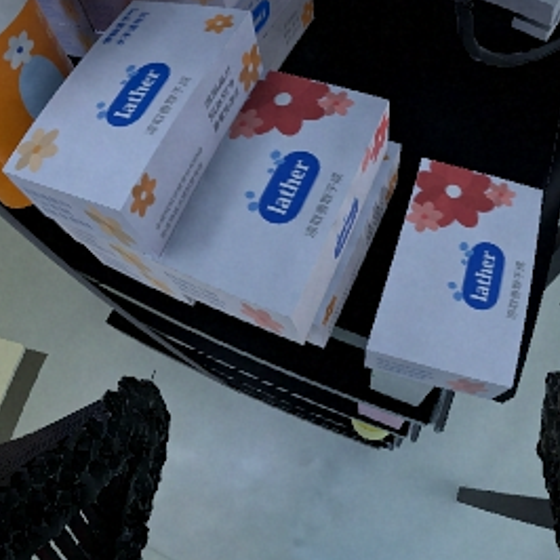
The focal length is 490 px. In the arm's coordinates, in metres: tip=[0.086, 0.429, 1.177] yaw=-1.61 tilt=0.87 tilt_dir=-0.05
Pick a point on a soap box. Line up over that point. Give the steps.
Soap box: pixel (253, 198)
Where the gripper would land: (355, 460)
Error right in the image ≈ -0.035 m
Error up in the image ≈ 0.080 m
Image right, in the arm's axes = (cos(yaw), sin(yaw)) = (cos(-1.61), sin(-1.61)) = (-0.039, -0.999)
Image up, in the arm's axes = (-sin(yaw), cos(yaw)) = (0.999, -0.039)
Move = error right · image right + error up · image up = -0.035 · (-0.039, -0.999) + 0.080 · (0.999, -0.039) = (0.081, 0.032) m
Goal = tip + move = (0.086, 0.429) + (0.081, 0.032) = (0.167, 0.461) m
Length of the move = √(0.081² + 0.032²) = 0.087 m
Lined up before moving (within 0.02 m)? 0.087 ≥ 0.02, so no
